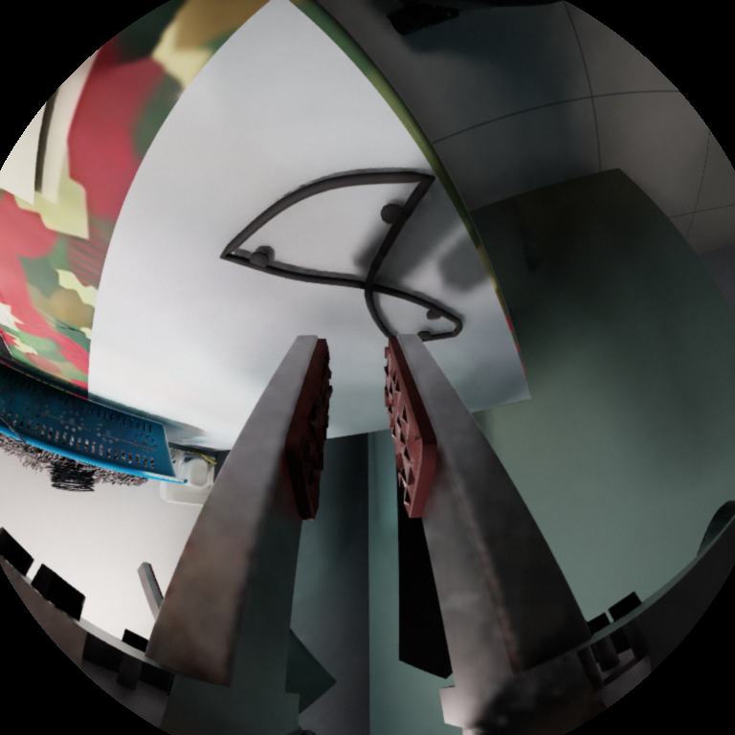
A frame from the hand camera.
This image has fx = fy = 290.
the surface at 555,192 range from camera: 25.3 in.
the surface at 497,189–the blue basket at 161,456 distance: 40.4 in.
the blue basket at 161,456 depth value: 9.3 in.
